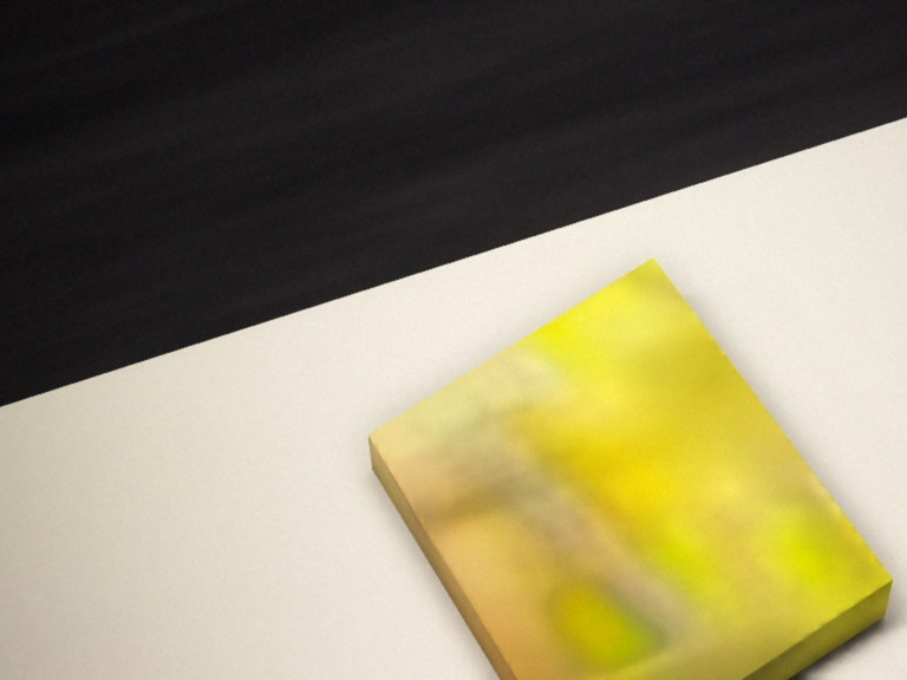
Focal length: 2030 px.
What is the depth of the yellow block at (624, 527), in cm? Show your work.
True span ~ 7.6 cm
Edges: (467, 625), (781, 430)
Span in the image = sqrt((781 - 467)**2 + (625 - 430)**2) = 370 px
Distance from the camera = focal length * true span / span in the image = 2030 * 7.6 / 370 = 41.7 cm
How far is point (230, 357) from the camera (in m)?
0.47
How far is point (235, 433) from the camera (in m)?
0.46
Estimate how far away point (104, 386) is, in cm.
46.6
